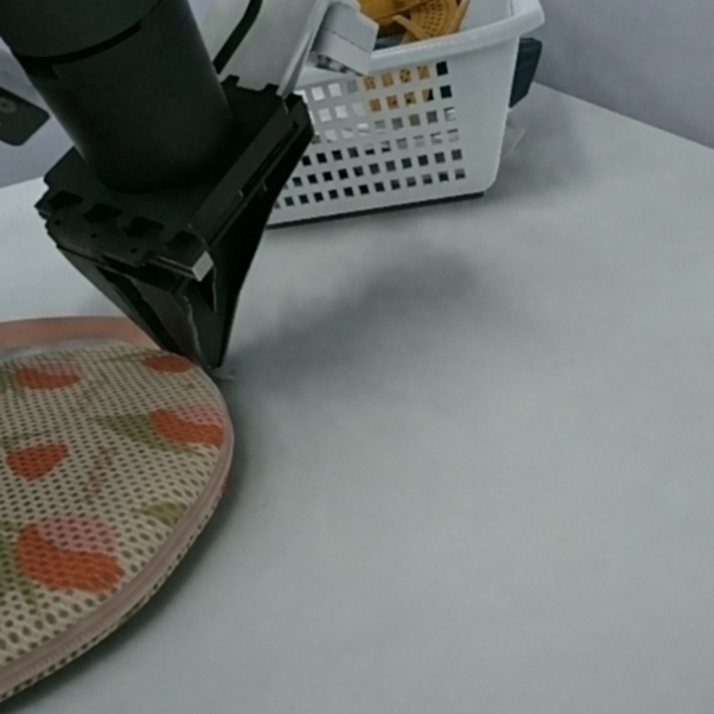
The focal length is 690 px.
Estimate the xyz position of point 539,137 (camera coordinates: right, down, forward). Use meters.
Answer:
(0.140, -0.169, 0.534)

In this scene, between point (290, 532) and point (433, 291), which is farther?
point (433, 291)

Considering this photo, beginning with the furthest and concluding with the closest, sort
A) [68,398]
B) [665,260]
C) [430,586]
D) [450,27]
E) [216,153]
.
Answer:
1. [450,27]
2. [665,260]
3. [68,398]
4. [216,153]
5. [430,586]

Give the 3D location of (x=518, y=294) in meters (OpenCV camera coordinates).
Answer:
(0.077, -0.030, 0.332)

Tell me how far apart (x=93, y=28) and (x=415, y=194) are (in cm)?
27.3

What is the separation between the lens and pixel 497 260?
36.8 centimetres

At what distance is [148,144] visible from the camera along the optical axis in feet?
0.759

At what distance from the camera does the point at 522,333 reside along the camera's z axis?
30.2 centimetres

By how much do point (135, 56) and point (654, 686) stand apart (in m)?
0.221

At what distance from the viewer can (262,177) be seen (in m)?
0.272

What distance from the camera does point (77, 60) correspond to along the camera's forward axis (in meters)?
0.204

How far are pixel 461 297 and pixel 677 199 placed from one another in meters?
0.143

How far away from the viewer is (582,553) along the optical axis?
0.647 ft

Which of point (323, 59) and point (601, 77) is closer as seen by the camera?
point (323, 59)

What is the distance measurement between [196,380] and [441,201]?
238mm

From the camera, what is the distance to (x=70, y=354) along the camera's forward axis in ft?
1.048

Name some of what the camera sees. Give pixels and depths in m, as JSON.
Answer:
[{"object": "white plastic basket", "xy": [480, 132], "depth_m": 0.410}]

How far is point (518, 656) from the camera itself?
175 mm
